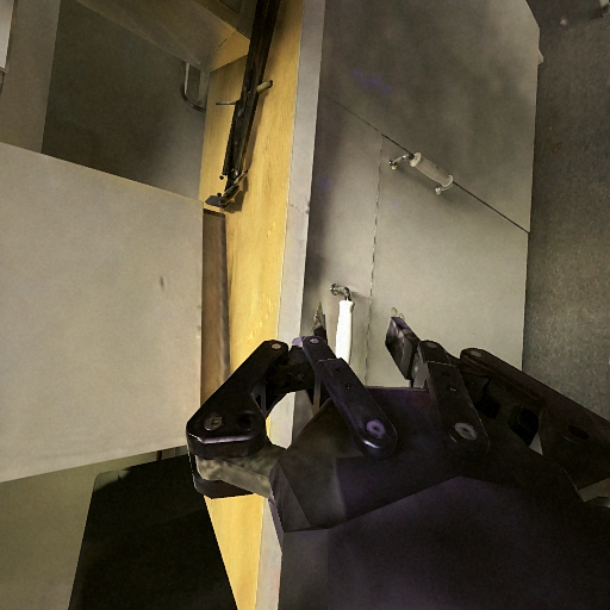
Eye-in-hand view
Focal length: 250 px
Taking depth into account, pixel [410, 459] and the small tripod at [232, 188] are 39.7 centimeters apart.
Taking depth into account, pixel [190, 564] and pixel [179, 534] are 7.6 centimeters apart.
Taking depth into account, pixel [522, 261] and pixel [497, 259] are 16.4 centimeters apart.
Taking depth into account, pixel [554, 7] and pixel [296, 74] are 117.7 centimeters apart.
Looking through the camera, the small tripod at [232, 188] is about 37.2 centimeters away.
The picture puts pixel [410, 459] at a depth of 6.9 centimeters.
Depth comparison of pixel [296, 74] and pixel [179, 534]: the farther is pixel [179, 534].
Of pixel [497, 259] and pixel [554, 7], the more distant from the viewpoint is pixel [554, 7].
